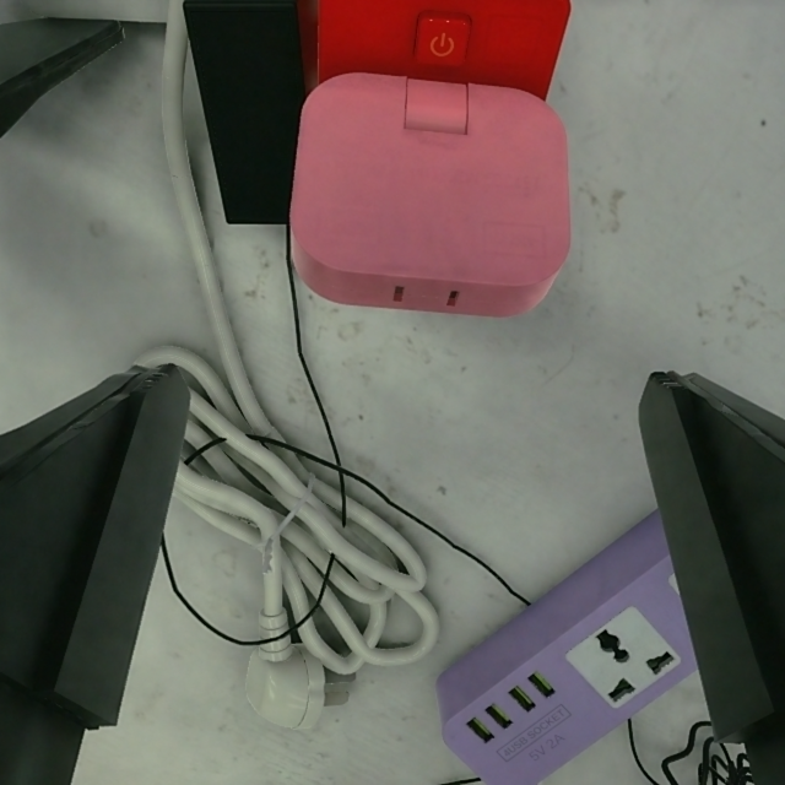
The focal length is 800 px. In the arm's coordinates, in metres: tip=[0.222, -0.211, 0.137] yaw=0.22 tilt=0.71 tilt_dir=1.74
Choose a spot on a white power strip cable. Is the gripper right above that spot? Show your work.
White power strip cable: at (210, 288)
Spot straight below the gripper: (396, 258)
Offset right in the image ≈ -0.069 m
Offset up in the image ≈ -0.010 m
Image right, in the arm's axes = (cos(yaw), sin(yaw)) = (cos(0.22), sin(0.22)) = (0.976, 0.218)
Image up, in the arm's axes = (-sin(yaw), cos(yaw)) = (-0.218, 0.976)
Move = offset right × image right + offset up × image up = -0.069 × (0.976, 0.218) + (-0.010) × (-0.218, 0.976) = (-0.065, -0.025) m
Target = tip + move = (0.222, -0.211) + (-0.065, -0.025) = (0.157, -0.236) m
Length of the move = √((-0.065)² + (-0.025)²) = 0.070 m
Lined up (within 0.02 m)? 0.070 ≥ 0.02, so no
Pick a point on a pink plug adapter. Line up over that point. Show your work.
Pink plug adapter: at (466, 160)
Spot straight below the gripper: (396, 258)
Offset right in the image ≈ 0.015 m
Offset up in the image ≈ 0.037 m
Image right, in the arm's axes = (cos(yaw), sin(yaw)) = (cos(0.22), sin(0.22)) = (0.976, 0.218)
Image up, in the arm's axes = (-sin(yaw), cos(yaw)) = (-0.218, 0.976)
Move = offset right × image right + offset up × image up = 0.015 × (0.976, 0.218) + 0.037 × (-0.218, 0.976) = (0.007, 0.039) m
Target = tip + move = (0.222, -0.211) + (0.007, 0.039) = (0.229, -0.172) m
Length of the move = √(0.007² + 0.039²) = 0.040 m
Lined up to begin with (within 0.02 m)? 0.040 ≥ 0.02, so no
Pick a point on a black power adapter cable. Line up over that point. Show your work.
Black power adapter cable: at (410, 515)
Spot straight below the gripper: (396, 258)
Offset right in the image ≈ 0.005 m
Offset up in the image ≈ -0.102 m
Image right, in the arm's axes = (cos(yaw), sin(yaw)) = (cos(0.22), sin(0.22)) = (0.976, 0.218)
Image up, in the arm's axes = (-sin(yaw), cos(yaw)) = (-0.218, 0.976)
Move = offset right × image right + offset up × image up = 0.005 × (0.976, 0.218) + (-0.102) × (-0.218, 0.976) = (0.027, -0.098) m
Target = tip + move = (0.222, -0.211) + (0.027, -0.098) = (0.249, -0.309) m
Length of the move = √(0.027² + (-0.098)²) = 0.102 m
Lined up to begin with (within 0.02 m)? 0.102 ≥ 0.02, so no
